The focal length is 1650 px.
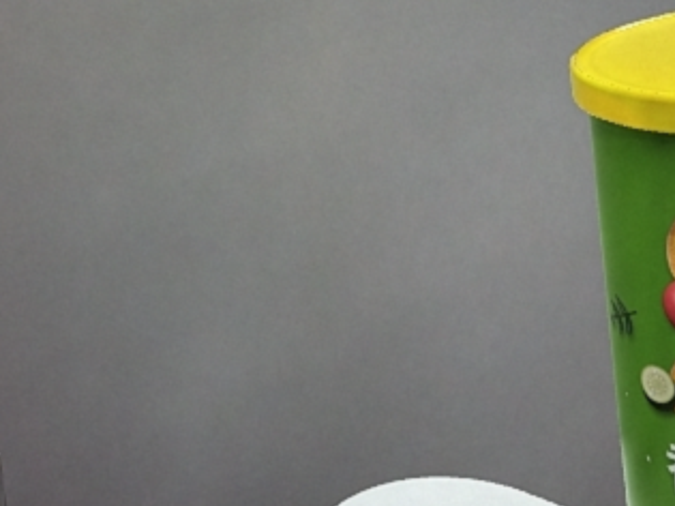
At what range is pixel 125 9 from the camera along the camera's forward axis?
2.828ft

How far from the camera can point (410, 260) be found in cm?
113.6

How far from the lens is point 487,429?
128.9 centimetres

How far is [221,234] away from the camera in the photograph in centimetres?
97.2

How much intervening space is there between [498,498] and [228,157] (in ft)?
1.33

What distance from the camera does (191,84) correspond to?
916 millimetres

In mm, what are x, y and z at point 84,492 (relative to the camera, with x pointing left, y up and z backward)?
(140, -133, -942)

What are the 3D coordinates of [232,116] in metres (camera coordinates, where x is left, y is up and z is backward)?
(0.059, 0.077, -0.950)

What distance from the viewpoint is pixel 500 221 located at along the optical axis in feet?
3.99

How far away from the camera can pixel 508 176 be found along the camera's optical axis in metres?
1.21

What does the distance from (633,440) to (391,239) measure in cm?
78.7

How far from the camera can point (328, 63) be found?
1004 mm

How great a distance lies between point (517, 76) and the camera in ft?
3.86

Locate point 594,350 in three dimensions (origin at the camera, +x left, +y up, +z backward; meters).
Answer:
(-0.219, -0.084, -1.400)
